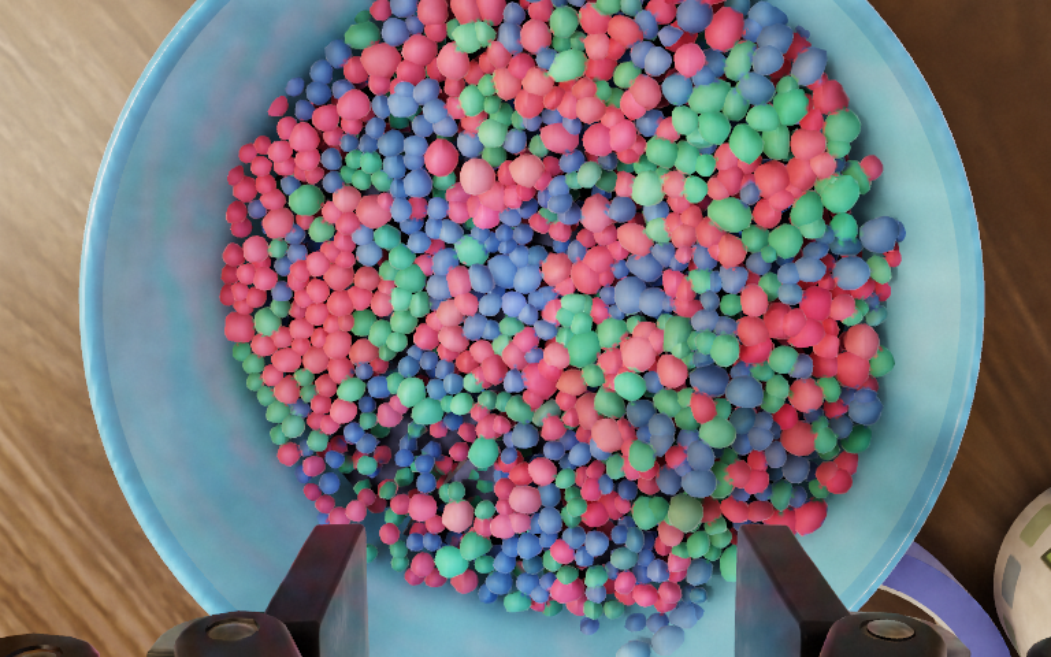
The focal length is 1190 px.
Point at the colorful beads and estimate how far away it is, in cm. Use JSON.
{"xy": [508, 288], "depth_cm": 26.7}
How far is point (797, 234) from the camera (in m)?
0.243
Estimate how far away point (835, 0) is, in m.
0.222
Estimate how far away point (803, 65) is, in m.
0.234
